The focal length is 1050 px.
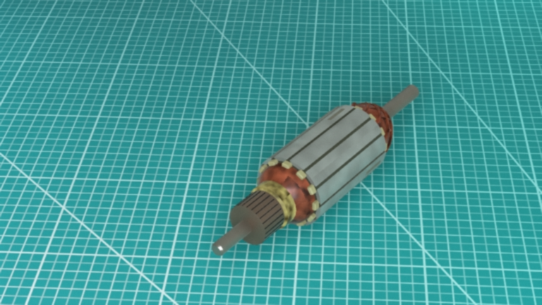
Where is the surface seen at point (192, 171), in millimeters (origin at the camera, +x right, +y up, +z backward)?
(-35, -9, -463)

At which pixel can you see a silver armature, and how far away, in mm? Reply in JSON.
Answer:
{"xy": [314, 176], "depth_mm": 413}

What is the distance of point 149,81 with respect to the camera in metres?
0.527

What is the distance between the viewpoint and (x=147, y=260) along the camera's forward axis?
414 millimetres

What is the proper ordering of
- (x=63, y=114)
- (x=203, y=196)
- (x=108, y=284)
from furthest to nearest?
(x=63, y=114) → (x=203, y=196) → (x=108, y=284)

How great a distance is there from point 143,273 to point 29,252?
4.9 centimetres

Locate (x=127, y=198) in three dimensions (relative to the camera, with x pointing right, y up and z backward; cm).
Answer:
(-6.1, -2.0, -44.7)

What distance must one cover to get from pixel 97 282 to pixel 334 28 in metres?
0.227

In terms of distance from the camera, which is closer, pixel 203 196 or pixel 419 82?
pixel 203 196

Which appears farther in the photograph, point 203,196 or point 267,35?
point 267,35

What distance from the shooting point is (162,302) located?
0.394 meters

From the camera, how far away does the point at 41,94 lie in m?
0.519

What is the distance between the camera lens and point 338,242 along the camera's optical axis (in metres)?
0.421

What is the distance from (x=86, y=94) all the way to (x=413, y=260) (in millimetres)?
194

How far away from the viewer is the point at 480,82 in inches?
20.49

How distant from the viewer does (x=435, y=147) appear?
18.70 inches

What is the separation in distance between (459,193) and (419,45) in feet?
0.426

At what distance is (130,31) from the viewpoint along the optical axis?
0.572m
